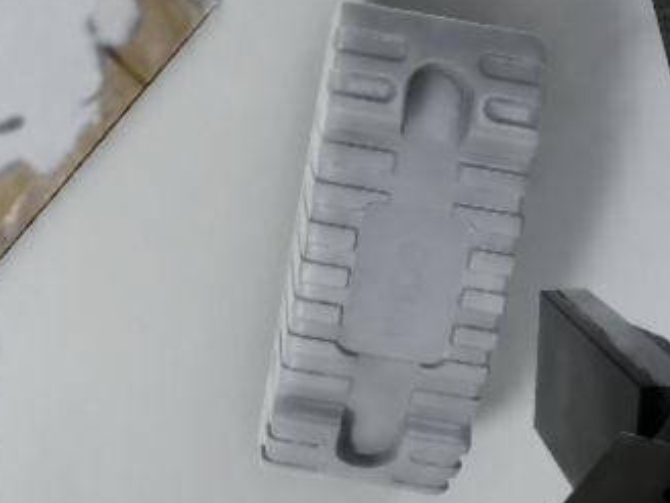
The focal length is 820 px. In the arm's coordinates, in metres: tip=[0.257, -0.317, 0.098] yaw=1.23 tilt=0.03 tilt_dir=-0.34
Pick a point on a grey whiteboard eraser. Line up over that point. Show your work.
Grey whiteboard eraser: pixel (442, 109)
Where the gripper would land: (280, 181)
Error right in the picture ≈ 0.043 m
Error up in the picture ≈ 0.027 m
Picture right, in the arm's axes = (cos(yaw), sin(yaw)) = (cos(1.23), sin(1.23)) = (0.334, 0.942)
Picture up, in the arm's axes = (-sin(yaw), cos(yaw)) = (-0.942, 0.334)
Move = error right · picture right + error up · picture up = 0.043 · (0.334, 0.942) + 0.027 · (-0.942, 0.334) = (-0.011, 0.050) m
New position = tip + move = (0.257, -0.317) + (-0.011, 0.050) = (0.246, -0.267) m
Distance to move = √((-0.011)² + 0.050²) = 0.051 m
Already lined up (within 0.02 m)? 0.051 ≥ 0.02, so no
